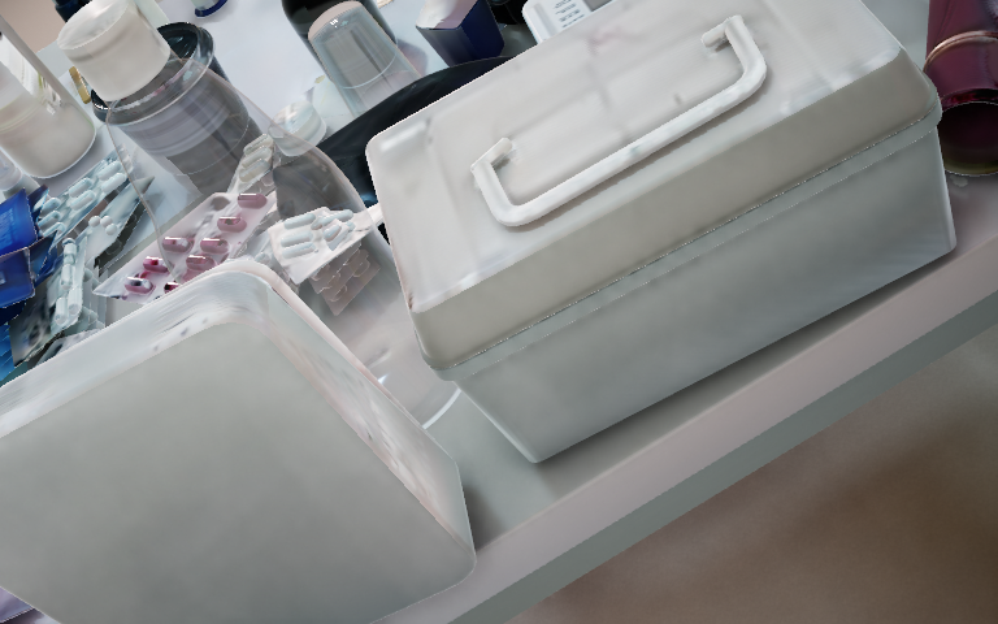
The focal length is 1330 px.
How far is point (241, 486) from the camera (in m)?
0.474
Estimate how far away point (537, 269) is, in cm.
49.8
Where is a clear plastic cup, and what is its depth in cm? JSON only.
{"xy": [368, 59], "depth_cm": 77.3}
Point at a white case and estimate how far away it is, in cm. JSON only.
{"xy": [792, 165], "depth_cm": 49.1}
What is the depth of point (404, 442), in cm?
51.4
